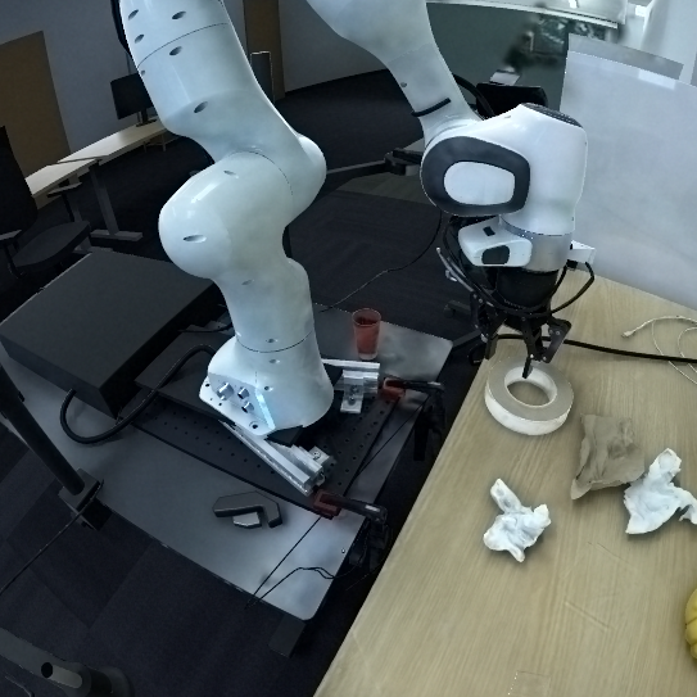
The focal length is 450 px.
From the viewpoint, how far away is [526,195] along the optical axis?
1.380 ft

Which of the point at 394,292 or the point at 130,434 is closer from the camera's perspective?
the point at 130,434

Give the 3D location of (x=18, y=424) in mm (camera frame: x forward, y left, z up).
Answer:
(512, 466, -88)

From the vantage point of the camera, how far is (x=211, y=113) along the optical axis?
403 mm

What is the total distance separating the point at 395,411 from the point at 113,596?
1176mm

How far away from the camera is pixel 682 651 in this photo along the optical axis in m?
0.32

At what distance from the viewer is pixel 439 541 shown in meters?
0.47

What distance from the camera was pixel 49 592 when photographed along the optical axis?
1.18 metres

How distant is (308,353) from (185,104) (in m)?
0.36

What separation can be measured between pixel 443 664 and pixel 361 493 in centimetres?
30.1

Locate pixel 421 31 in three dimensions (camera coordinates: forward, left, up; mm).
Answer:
(401, -68, 344)

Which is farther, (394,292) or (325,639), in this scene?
(394,292)

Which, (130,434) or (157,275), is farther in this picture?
(157,275)

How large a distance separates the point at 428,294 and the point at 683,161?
164.3 cm

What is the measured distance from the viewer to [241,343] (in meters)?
0.59

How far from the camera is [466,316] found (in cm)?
213.6

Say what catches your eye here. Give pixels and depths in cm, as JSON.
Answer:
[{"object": "white crumpled tissue", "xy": [524, 524], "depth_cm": 43.3}, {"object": "brown paper", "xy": [601, 461], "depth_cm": 51.4}]

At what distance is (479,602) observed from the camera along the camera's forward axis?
409 millimetres
